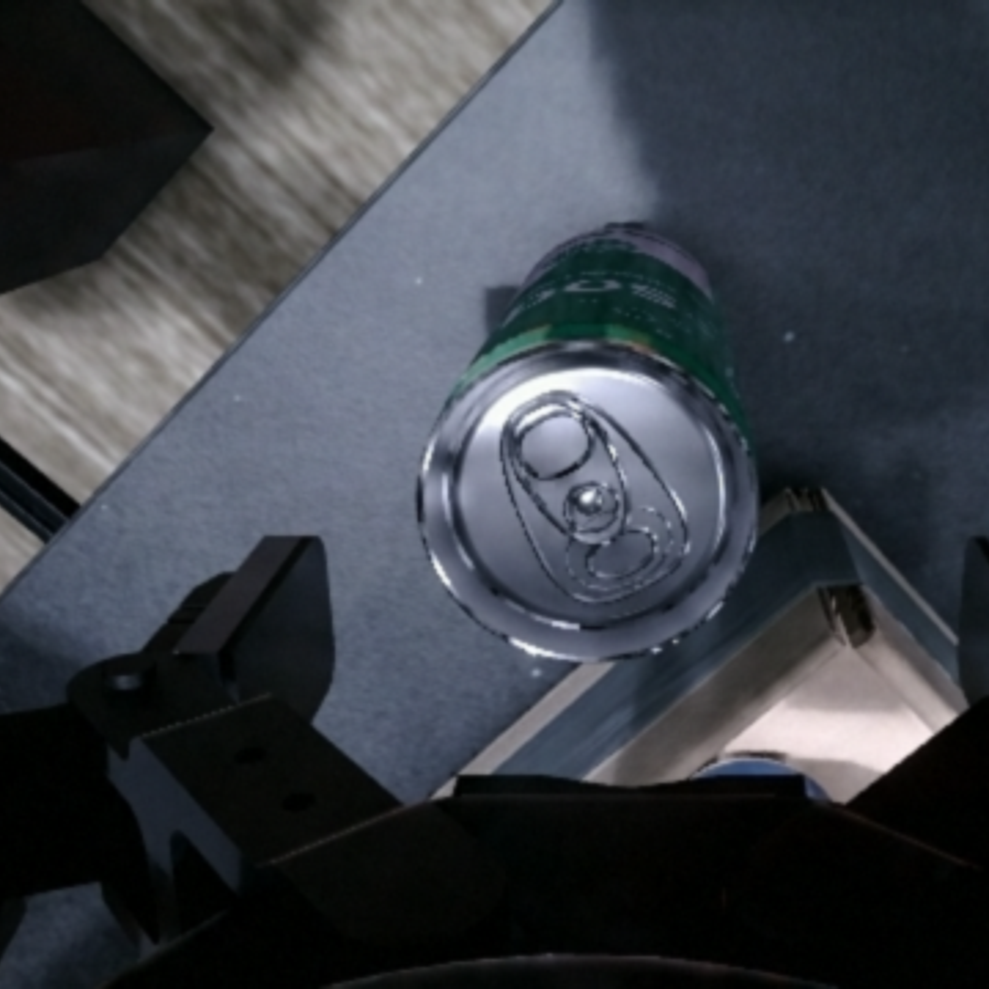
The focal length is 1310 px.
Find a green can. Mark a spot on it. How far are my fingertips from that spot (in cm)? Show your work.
Where the fingertips would meet: pixel (646, 584), depth ≈ 18.1 cm
Green can: pixel (611, 339), depth ≈ 18.9 cm
Ahead = object depth - fingertip depth = 18.9 - 18.1 = 0.8 cm
Right of the fingertips ≈ -0.5 cm
Down from the fingertips ≈ -3.5 cm
Distance = √(ahead² + right² + down²) = √(0.8² + (-0.5)² + (-3.5)²) = 3.6 cm
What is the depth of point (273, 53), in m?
0.964
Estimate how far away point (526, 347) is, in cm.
18.9
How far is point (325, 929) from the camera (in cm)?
8.4
